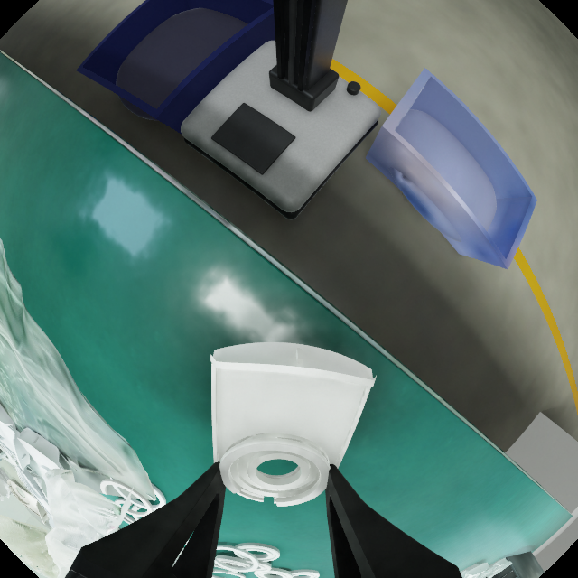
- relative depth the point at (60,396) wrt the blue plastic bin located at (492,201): -64.5cm
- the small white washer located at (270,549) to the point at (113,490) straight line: 14.1cm
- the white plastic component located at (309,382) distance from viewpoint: 8.8cm
